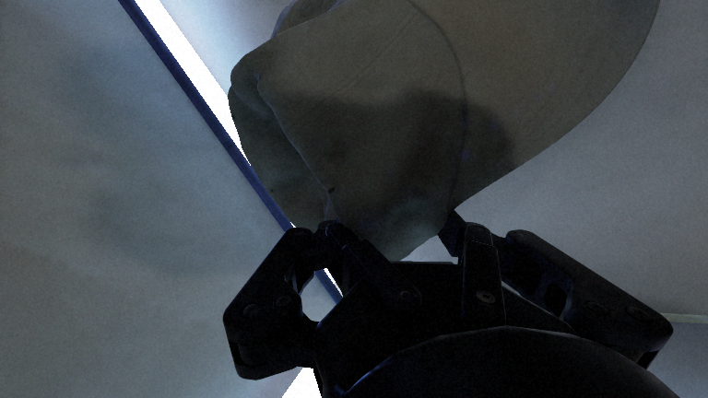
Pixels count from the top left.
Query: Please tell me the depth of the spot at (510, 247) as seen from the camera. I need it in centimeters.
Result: approx. 11.9 cm
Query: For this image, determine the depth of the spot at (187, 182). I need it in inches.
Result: approx. 11.7 in
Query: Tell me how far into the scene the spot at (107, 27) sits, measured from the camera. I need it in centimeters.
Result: approx. 28.3 cm
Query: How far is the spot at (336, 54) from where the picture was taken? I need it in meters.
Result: approx. 0.110 m
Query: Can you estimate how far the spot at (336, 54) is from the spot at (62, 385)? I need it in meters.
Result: approx. 0.346 m
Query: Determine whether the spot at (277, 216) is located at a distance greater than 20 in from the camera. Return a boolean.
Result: false
